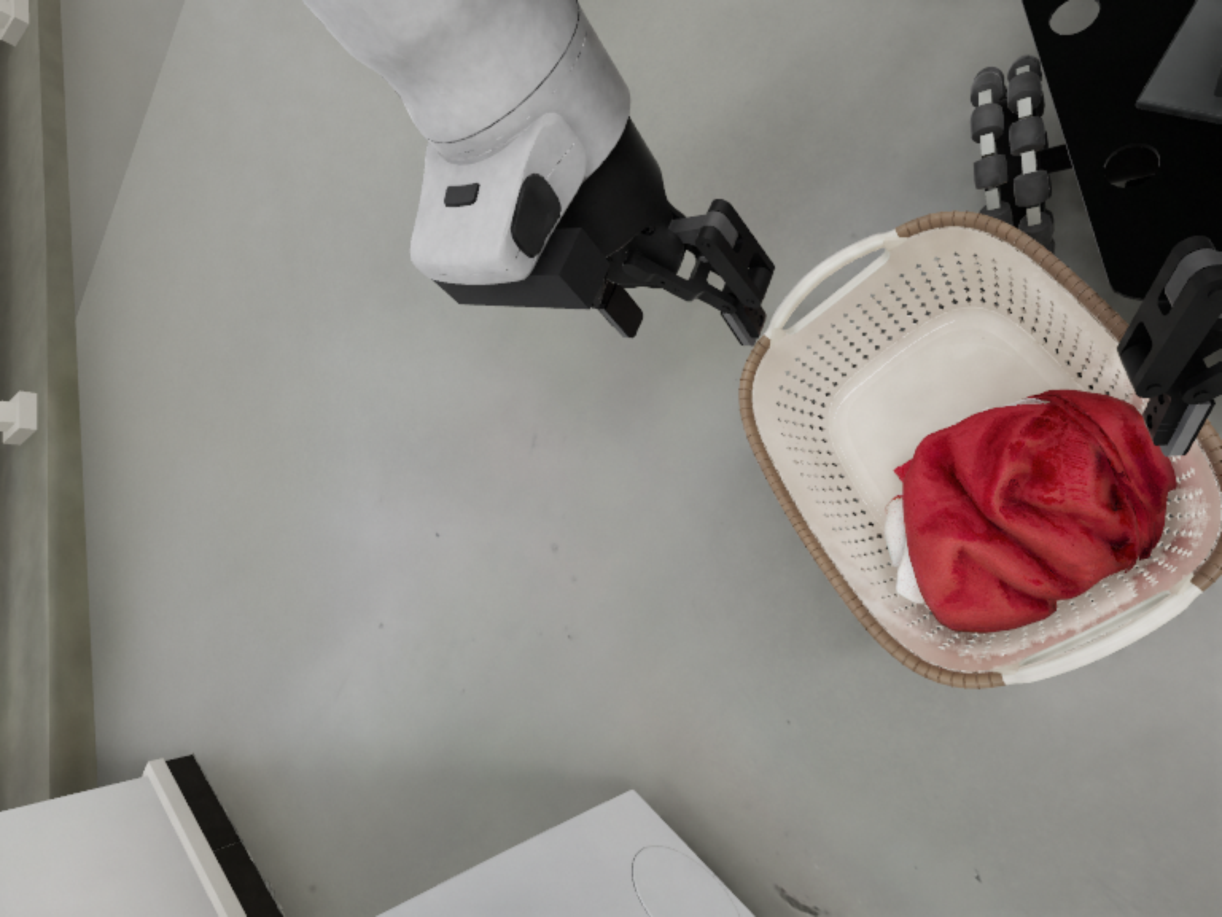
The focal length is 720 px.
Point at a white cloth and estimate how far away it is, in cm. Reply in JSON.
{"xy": [895, 545], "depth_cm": 57.1}
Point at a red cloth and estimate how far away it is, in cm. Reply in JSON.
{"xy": [1095, 502], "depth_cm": 48.5}
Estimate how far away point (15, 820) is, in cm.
99.8
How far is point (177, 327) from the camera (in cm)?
139.8
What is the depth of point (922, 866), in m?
0.595
